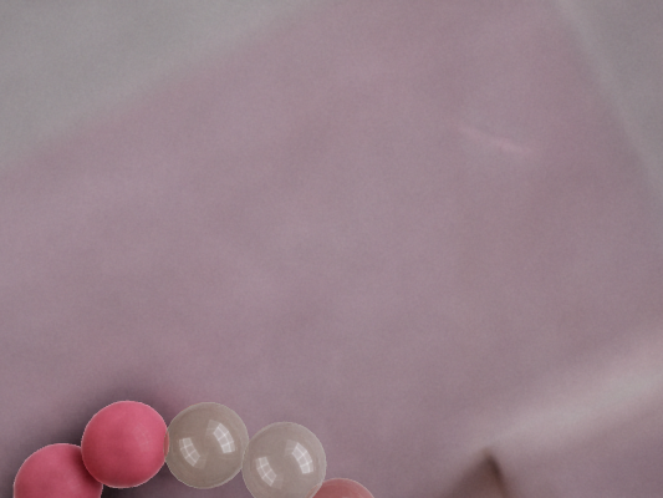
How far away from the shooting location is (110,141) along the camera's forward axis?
0.330ft

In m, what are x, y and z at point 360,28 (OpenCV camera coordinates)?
(0.004, -0.028, 0.100)

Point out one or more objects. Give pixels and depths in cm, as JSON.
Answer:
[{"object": "multicoloured bead bracelet", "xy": [197, 435], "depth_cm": 9.1}]

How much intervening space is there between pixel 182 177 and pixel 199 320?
0.061 ft

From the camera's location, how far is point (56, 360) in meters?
0.101

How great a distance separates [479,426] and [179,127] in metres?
0.055

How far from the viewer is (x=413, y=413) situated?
0.330 feet

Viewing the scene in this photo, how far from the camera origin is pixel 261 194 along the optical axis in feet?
0.330

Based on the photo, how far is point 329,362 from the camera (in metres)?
0.101

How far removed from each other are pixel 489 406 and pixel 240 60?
0.055 m

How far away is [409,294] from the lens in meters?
0.100

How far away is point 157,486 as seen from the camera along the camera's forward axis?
4.00 inches

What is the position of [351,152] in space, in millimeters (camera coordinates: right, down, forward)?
(3, -12, 100)

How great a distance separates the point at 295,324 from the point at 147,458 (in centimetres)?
2.4

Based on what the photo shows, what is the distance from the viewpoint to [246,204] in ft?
0.330
